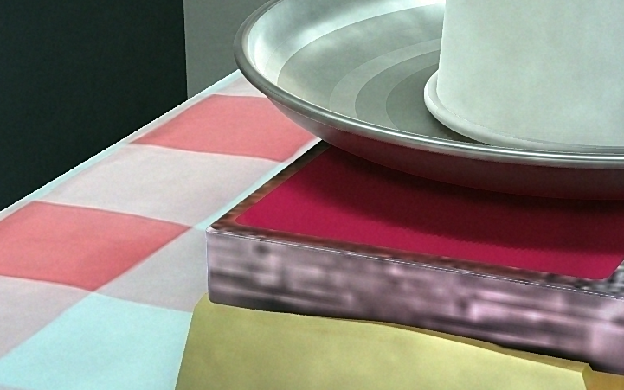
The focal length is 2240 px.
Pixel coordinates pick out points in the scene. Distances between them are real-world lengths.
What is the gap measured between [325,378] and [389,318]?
16 mm

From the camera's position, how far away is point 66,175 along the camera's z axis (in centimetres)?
50.7

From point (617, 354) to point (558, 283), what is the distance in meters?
0.015

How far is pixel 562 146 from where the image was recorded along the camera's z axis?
40.4 centimetres

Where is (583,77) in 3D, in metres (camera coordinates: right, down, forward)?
(0.048, -0.021, 0.401)

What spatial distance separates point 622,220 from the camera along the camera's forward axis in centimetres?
38.3

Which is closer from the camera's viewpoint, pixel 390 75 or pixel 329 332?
pixel 329 332

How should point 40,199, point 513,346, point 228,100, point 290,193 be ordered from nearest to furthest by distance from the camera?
1. point 513,346
2. point 290,193
3. point 40,199
4. point 228,100

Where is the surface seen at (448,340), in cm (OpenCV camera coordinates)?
(2.2, 2.4, 36.7)

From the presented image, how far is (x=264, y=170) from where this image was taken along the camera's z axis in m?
0.505

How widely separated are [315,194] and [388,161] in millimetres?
16

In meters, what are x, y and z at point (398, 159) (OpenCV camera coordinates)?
(0.015, -0.006, 0.386)

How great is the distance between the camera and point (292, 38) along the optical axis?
45.7 centimetres

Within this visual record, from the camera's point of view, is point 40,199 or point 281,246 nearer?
point 281,246

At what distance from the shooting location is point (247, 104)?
1.802ft

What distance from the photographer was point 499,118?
1.351ft

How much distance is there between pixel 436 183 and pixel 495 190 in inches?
0.70

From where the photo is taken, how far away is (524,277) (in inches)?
14.22

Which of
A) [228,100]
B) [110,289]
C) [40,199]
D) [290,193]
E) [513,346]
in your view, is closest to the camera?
[513,346]

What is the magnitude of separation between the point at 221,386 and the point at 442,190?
0.172 ft

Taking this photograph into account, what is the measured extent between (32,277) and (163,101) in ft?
1.221

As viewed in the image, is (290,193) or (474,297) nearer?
(474,297)

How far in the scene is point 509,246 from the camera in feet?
1.225
